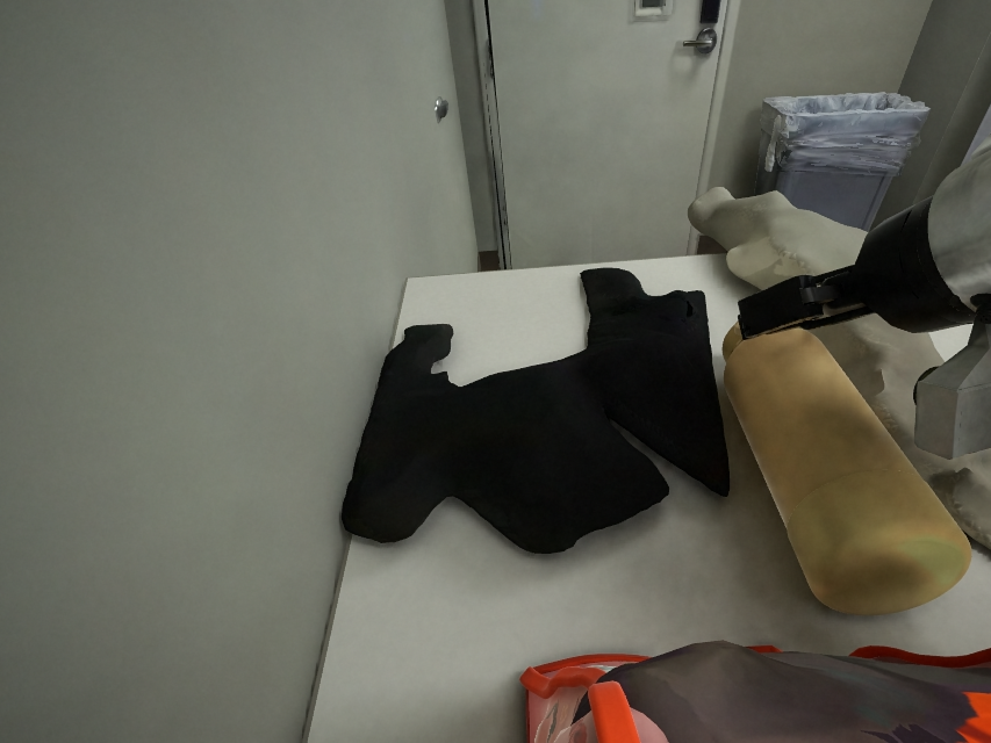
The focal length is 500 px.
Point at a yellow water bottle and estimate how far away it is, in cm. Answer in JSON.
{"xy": [854, 496], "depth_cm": 30.3}
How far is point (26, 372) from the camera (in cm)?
15.2
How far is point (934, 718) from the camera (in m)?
0.15
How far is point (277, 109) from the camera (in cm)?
34.4
